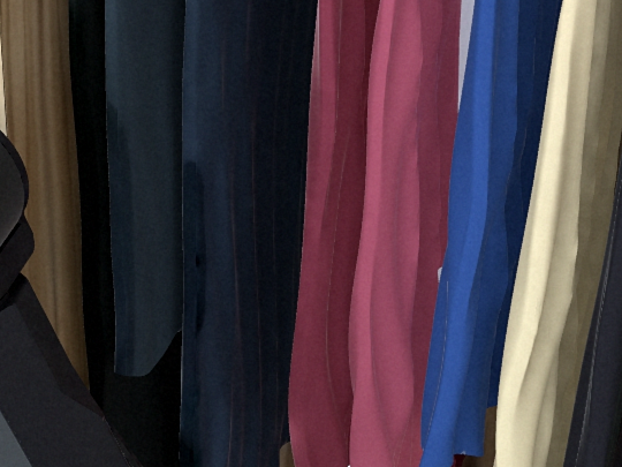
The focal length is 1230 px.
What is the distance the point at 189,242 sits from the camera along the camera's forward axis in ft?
4.430

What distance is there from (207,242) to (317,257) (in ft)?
0.662

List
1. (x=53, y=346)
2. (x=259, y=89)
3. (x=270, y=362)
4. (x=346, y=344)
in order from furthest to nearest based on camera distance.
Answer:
(x=270, y=362), (x=259, y=89), (x=346, y=344), (x=53, y=346)

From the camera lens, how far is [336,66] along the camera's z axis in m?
1.116

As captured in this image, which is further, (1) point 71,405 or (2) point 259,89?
(2) point 259,89

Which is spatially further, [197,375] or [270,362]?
[270,362]

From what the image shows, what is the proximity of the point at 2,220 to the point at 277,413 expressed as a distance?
35.47 inches

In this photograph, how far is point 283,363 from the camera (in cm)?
168.0

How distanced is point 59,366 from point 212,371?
1.789 feet

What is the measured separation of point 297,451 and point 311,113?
1.231 feet

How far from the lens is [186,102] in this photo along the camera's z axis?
127.9 cm

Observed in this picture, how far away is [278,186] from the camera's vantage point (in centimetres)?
151.6

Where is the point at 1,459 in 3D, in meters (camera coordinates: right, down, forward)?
(-0.231, 0.168, 0.920)

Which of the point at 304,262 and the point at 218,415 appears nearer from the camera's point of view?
the point at 304,262

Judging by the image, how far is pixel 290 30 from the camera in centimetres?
144.8

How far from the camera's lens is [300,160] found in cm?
155.9

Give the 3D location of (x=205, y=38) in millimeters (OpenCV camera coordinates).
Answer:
(-108, -199, 1256)

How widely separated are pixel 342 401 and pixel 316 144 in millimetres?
319

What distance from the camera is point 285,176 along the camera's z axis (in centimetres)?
153.6

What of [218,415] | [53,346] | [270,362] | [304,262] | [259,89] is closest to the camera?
[53,346]

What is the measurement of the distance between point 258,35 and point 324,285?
31.2 centimetres

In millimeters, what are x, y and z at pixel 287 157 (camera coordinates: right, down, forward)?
(-29, -94, 1530)

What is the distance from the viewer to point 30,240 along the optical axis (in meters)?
0.915
